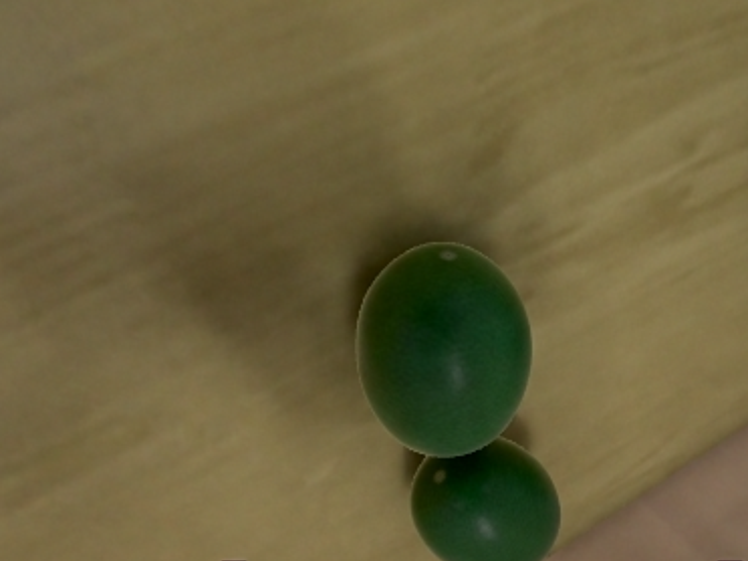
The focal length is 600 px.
(1) In 3D, how far are the fingertips from the green lime seen at (454,333)?
Solution: approx. 0.063 m
